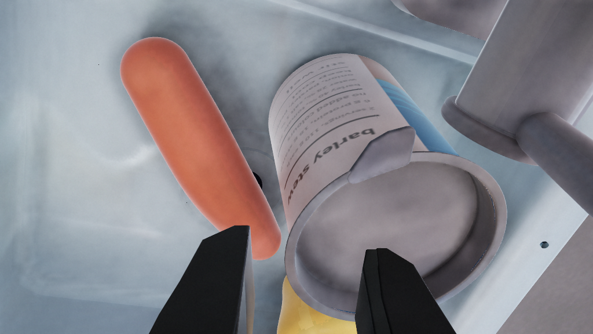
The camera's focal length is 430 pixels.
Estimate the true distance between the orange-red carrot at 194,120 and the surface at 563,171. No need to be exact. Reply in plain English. Going straight from the orange-red carrot at 194,120 to the surface at 563,171 covers 5 inches.
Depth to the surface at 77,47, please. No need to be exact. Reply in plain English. The distance from the camera to the surface at 77,47 is 6 inches.
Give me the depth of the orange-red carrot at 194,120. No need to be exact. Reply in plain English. The range from the camera to the orange-red carrot at 194,120 is 6 inches.
